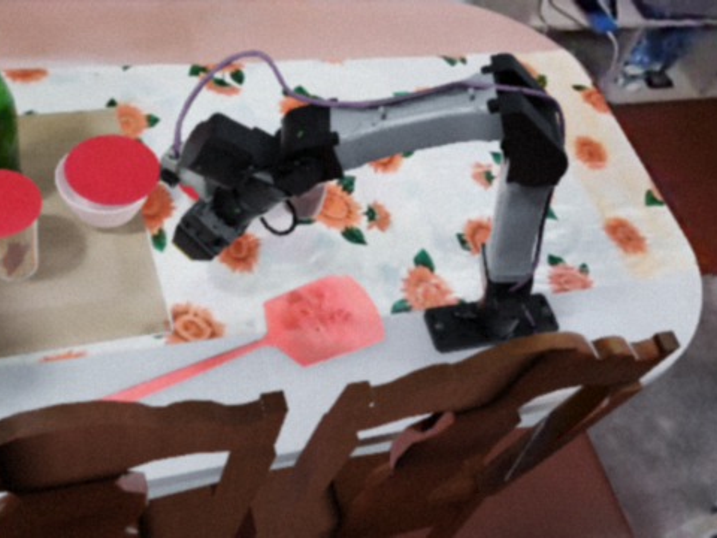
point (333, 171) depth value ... 0.95 meters
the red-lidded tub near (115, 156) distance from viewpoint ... 1.22 meters
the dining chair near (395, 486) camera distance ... 1.28 meters
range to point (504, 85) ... 0.91 meters
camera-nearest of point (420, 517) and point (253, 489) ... point (253, 489)
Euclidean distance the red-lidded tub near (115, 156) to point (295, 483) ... 0.51 meters
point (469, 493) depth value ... 1.50 meters
